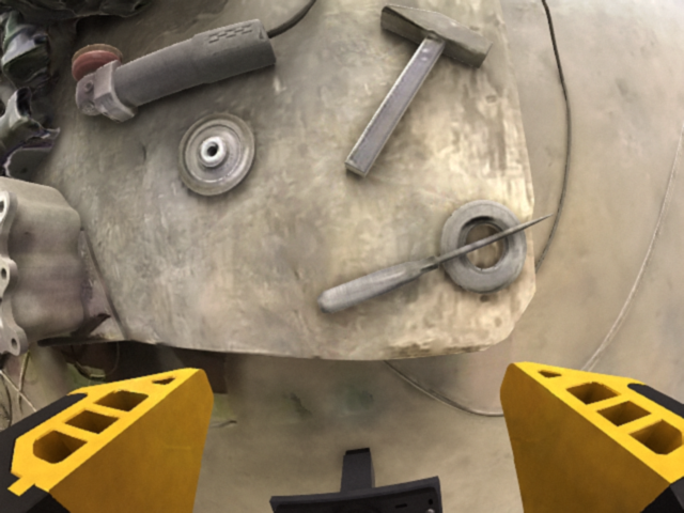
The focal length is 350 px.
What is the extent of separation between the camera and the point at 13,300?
251mm

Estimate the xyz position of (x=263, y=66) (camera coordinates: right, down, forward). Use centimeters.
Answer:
(-9.2, -22.1, 35.5)

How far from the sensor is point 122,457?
0.050m

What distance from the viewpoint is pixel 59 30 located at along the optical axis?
0.333 m

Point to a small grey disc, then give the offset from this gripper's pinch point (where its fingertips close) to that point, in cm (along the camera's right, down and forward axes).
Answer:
[205, 140], offset (-15.6, -16.6, 26.2)

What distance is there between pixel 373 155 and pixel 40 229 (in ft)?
1.278

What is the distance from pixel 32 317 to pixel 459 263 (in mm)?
477

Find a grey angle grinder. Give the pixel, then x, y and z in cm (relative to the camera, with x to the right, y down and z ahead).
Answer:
(229, 57), at (-12.2, -21.5, 31.7)

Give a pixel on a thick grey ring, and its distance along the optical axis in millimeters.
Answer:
(465, 267), 341 millimeters

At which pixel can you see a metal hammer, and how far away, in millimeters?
(448, 41), 322 millimeters

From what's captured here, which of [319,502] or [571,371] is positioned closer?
[571,371]

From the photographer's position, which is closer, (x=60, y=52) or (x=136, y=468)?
(x=136, y=468)

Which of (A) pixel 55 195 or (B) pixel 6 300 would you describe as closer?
(B) pixel 6 300

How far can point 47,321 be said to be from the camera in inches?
11.76

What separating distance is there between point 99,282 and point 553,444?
1.537 feet

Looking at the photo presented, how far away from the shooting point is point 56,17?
30.5 centimetres

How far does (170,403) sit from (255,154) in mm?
331

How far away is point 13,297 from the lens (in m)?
0.251

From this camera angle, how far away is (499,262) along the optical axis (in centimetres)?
34.4

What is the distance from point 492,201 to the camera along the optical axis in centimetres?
34.1

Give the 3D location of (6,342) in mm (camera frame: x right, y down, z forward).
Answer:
(-350, 90, 232)
